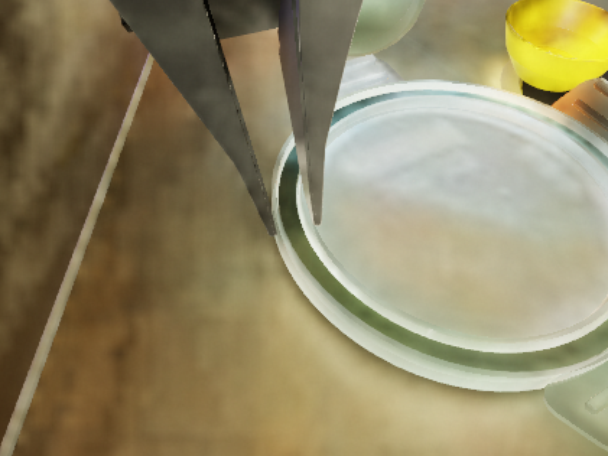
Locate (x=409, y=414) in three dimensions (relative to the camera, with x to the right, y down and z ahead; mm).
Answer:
(35, 62, 155)

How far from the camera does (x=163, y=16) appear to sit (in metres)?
0.112

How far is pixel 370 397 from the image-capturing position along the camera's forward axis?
0.159 metres

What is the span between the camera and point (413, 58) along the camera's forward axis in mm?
288

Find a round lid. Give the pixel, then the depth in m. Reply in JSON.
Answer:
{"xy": [481, 254], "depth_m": 0.186}

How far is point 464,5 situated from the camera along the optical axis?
0.334m

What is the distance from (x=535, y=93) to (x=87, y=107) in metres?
0.245

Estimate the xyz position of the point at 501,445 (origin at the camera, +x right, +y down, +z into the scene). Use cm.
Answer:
(6.4, 7.0, 14.9)

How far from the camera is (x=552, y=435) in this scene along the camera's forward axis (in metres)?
0.151

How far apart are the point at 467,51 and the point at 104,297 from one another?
25.3 centimetres

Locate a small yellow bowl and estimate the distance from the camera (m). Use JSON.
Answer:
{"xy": [539, 54], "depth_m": 0.246}

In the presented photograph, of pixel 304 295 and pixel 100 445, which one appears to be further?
pixel 304 295

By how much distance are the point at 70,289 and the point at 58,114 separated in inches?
2.53

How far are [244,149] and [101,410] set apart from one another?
9.6 centimetres

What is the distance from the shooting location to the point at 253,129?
0.800 feet

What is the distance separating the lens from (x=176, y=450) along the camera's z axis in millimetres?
148

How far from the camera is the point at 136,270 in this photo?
0.622 ft
